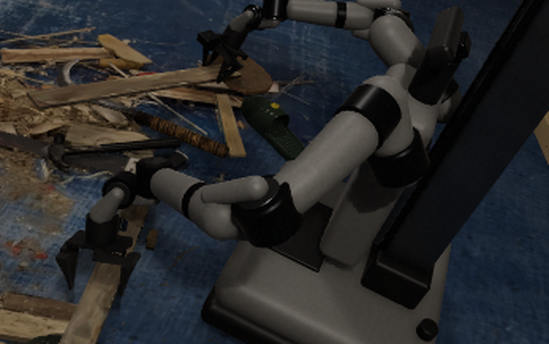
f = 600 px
Input: If I'm looking through this camera, how far away is point (399, 57)?
Output: 1.17 metres
Input: For point (214, 113) and point (453, 233), which is farther from the camera?
Output: Point (214, 113)
Input: What's the spatial distance between the black handled hammer near (163, 143) and point (451, 137)?
Output: 0.87 metres
